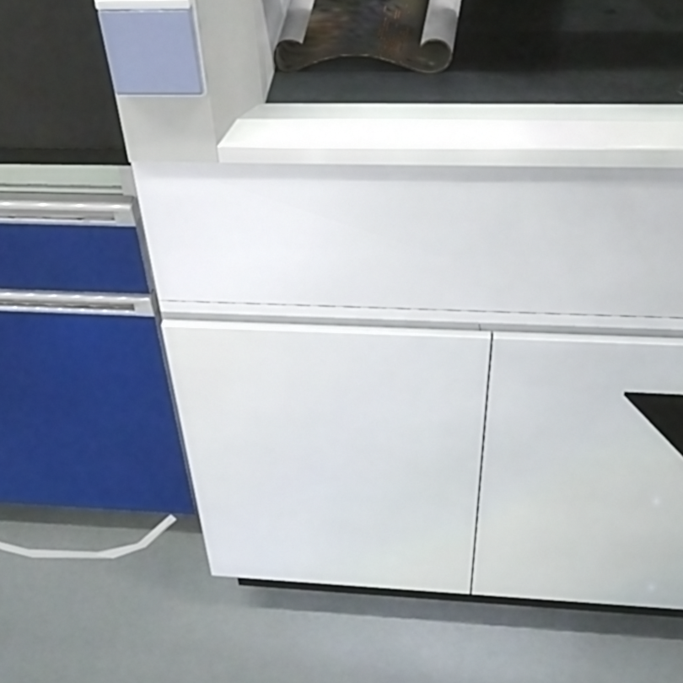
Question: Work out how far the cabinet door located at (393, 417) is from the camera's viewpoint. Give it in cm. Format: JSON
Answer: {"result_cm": 135}

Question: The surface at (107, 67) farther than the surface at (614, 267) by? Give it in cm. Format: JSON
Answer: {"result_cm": 21}

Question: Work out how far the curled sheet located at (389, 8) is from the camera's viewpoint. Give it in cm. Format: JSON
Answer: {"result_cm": 124}

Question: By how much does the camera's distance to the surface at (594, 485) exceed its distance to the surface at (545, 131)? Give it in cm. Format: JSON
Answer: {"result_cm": 31}

